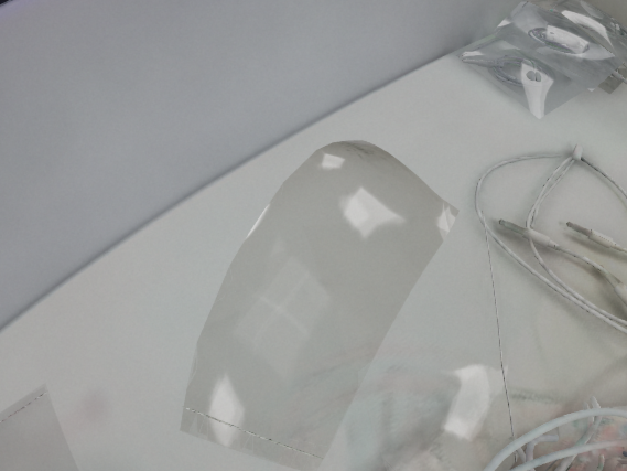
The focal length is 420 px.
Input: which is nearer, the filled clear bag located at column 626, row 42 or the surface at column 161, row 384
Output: The surface at column 161, row 384
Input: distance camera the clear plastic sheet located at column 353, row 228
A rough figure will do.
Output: 0.16 m
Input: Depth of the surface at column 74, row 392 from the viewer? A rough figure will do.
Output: 0.15 m
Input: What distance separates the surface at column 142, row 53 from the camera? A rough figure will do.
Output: 0.16 m
